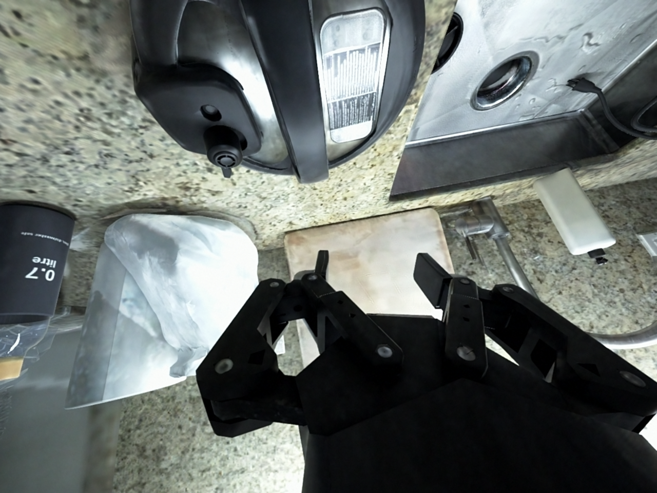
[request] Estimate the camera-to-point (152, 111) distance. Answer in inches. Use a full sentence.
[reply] The distance between the lens and point (152, 111) is 7.0in.
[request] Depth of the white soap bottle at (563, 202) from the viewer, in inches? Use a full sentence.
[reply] The camera is separated from the white soap bottle at (563, 202) by 19.1in.
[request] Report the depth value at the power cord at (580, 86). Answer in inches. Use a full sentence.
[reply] From where the picture was taken, the power cord at (580, 86) is about 18.0in away.
